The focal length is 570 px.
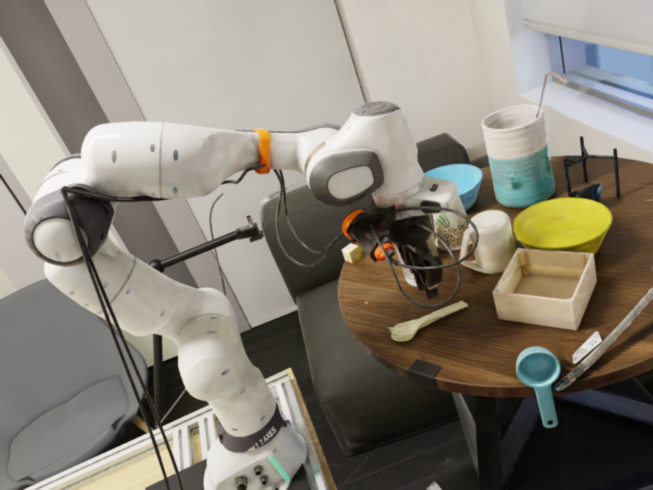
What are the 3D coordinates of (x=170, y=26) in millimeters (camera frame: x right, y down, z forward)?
(-641, -899, 2354)

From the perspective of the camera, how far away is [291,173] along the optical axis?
8.956ft

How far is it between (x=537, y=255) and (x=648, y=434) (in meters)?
0.498

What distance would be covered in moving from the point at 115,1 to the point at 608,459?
228.5 centimetres

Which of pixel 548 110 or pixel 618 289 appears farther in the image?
pixel 548 110

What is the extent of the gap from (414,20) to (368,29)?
20.9 centimetres

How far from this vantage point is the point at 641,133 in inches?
70.48

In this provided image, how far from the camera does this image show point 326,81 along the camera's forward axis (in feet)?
8.423

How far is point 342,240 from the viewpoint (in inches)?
96.72

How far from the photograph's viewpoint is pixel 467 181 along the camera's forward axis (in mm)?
1404

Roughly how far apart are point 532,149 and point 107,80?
1.860 m

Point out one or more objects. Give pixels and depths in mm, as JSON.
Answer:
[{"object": "fork", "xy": [416, 325], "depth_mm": 1042}, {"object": "tan wooden box", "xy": [553, 281], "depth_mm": 1034}, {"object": "teal measuring scoop", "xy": [536, 365], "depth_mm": 875}, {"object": "black wire stand", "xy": [565, 161], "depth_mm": 1182}, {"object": "yellow bowl", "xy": [583, 228], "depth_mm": 1121}, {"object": "ladle", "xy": [587, 344], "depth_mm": 891}]

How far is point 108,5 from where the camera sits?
7.483ft

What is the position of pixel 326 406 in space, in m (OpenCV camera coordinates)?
(-0.001, 0.569, 2.015)

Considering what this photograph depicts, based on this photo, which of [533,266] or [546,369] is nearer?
[546,369]

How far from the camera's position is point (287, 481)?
1115mm

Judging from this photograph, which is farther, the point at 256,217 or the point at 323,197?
the point at 256,217

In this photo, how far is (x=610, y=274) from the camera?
3.319 feet
